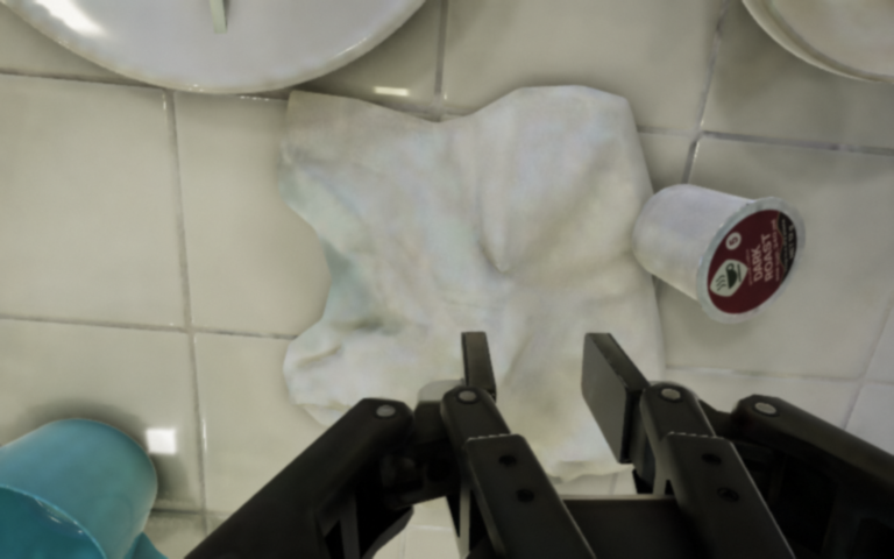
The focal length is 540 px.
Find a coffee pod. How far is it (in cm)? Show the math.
Location: (706, 232)
Endpoints: (706, 315), (725, 193)
Apparent size = sqrt((725 - 706)**2 + (315 - 193)**2) = 123 px
Physical size ~ 4.7 cm
Depth = focal length * physical size / apparent size = 540 * 4.7 / 123 = 20.6 cm
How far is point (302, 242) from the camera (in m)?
0.246
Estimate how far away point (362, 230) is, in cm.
24.0
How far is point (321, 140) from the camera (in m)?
0.230
